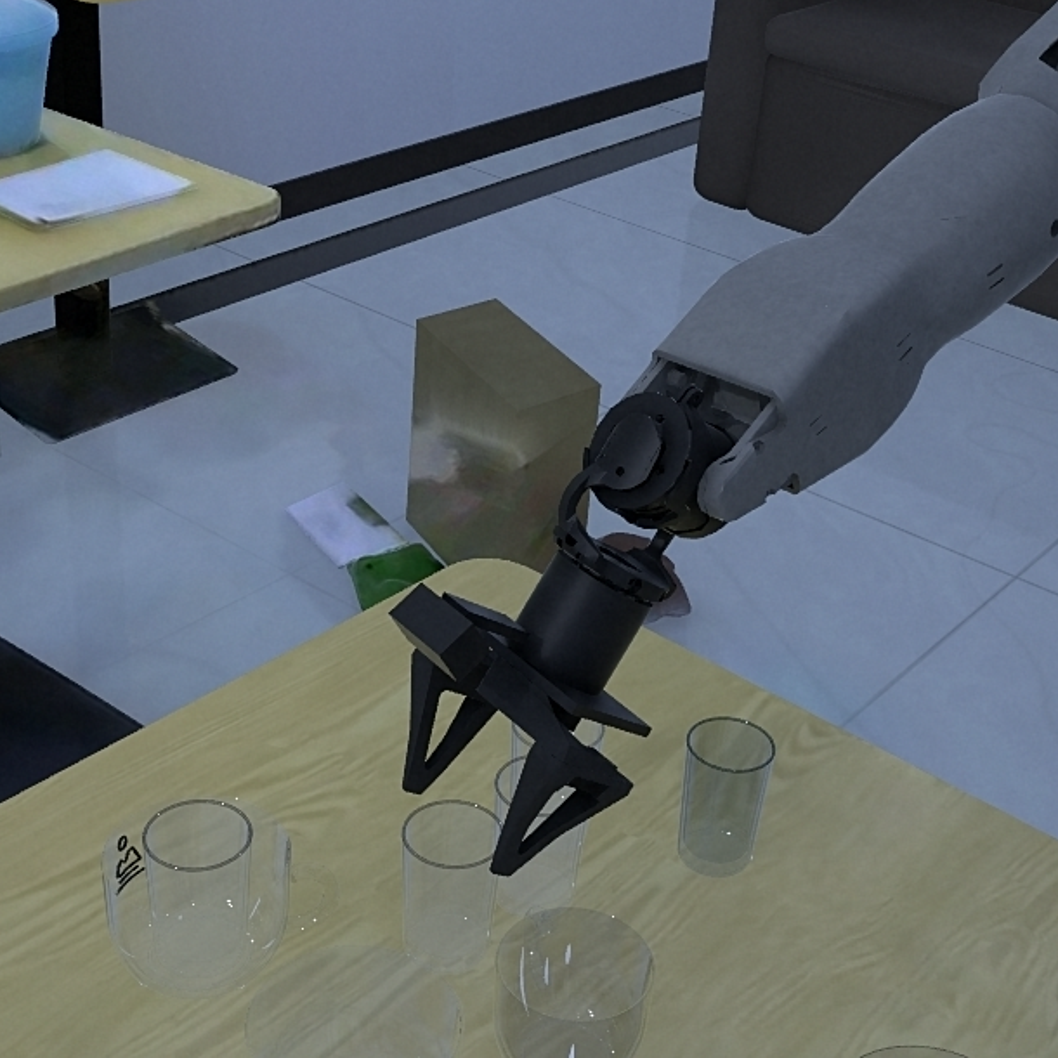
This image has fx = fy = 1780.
(1) Please tell me the depth of the clear glass container at (555,1010) as seen from the camera. Reply in plain English.
Solution: Along the camera's viewing axis, the clear glass container at (555,1010) is 920 mm out.
(2) What's the grasp width for the clear drinking glass at (739,750)? Reply in plain English.
Solution: For the clear drinking glass at (739,750), the width is 47 mm.
(3) Estimate the actual length of the clear drinking glass at (739,750). Reply in plain English.
Solution: From one end to the other, the clear drinking glass at (739,750) is roughly 92 mm.
